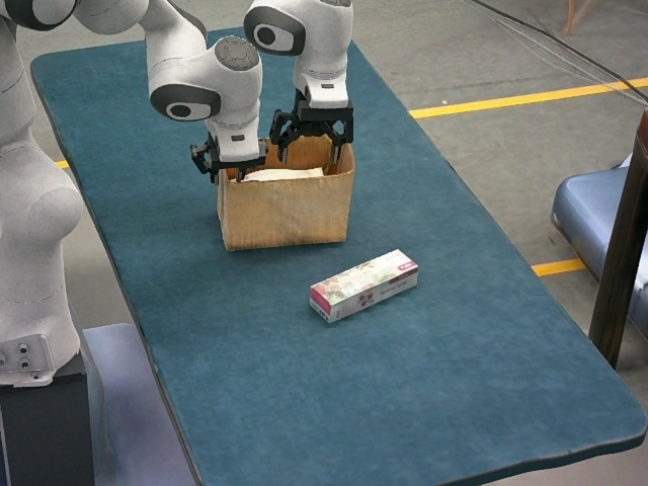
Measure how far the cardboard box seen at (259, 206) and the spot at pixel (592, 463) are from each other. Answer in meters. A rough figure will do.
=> 1.2
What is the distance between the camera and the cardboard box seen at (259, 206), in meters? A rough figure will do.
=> 2.4
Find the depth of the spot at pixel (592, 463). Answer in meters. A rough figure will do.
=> 3.1
